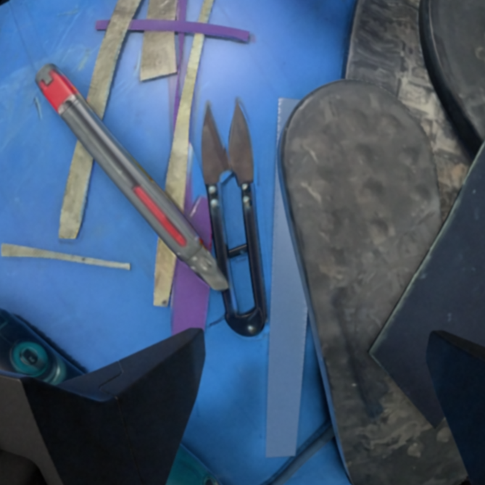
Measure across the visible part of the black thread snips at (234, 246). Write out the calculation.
True size ≈ 10.3 cm
Endpoints: (229, 130), (239, 334)
Size in the image = √((239 − 229)² + (334 − 130)²) = 204 px
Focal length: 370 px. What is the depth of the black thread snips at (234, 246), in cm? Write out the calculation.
Distance = focal length × true size ÷ size in the image = 370 × 10.3 ÷ 204 = 18.7 cm
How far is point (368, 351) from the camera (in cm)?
17.2
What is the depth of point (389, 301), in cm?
17.1
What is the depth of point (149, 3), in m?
0.149
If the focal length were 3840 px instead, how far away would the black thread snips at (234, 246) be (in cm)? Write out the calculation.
Distance = focal length × true size ÷ size in the image = 3840 × 10.3 ÷ 204 = 193.9 cm
